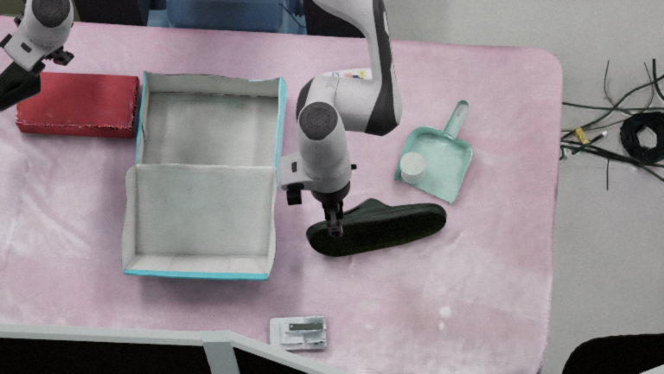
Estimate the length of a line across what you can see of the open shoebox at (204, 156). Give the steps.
Actual span ≈ 42.3 cm
Opposite edges: (196, 278), (210, 74)
Span in pixels = √((210 − 196)² + (278 − 74)²) = 204 px
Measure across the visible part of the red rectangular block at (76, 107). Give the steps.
Actual span ≈ 12.4 cm
Opposite edges: (75, 135), (78, 73)
Span in pixels = √((78 − 75)² + (135 − 73)²) = 62 px
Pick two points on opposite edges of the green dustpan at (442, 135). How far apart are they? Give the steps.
Actual span ≈ 18.2 cm
Opposite edges: (422, 191), (454, 105)
Span in pixels = √((454 − 422)² + (191 − 105)²) = 92 px
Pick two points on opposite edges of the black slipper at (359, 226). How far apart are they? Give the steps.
Actual span ≈ 27.4 cm
Opposite edges: (306, 238), (444, 209)
Span in pixels = √((444 − 306)² + (238 − 209)²) = 141 px
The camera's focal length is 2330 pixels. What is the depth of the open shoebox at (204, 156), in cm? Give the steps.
Depth = focal length × actual span / span in pixels = 2330 × 42.3 / 204 = 483.1 cm
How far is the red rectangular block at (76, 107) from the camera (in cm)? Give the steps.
Depth = focal length × actual span / span in pixels = 2330 × 12.4 / 62 = 466.0 cm
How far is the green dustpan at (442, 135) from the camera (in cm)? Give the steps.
Depth = focal length × actual span / span in pixels = 2330 × 18.2 / 92 = 460.9 cm
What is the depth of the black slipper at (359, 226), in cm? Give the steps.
Depth = focal length × actual span / span in pixels = 2330 × 27.4 / 141 = 452.8 cm
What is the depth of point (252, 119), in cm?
466.6
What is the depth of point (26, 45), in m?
4.29
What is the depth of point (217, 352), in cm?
352.1
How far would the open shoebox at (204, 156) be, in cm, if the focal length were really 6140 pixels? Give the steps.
Depth = focal length × actual span / span in pixels = 6140 × 42.3 / 204 = 1273.1 cm
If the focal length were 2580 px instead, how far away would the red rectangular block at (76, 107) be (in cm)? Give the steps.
Depth = focal length × actual span / span in pixels = 2580 × 12.4 / 62 = 516.0 cm
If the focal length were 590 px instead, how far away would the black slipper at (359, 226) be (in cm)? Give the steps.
Depth = focal length × actual span / span in pixels = 590 × 27.4 / 141 = 114.7 cm
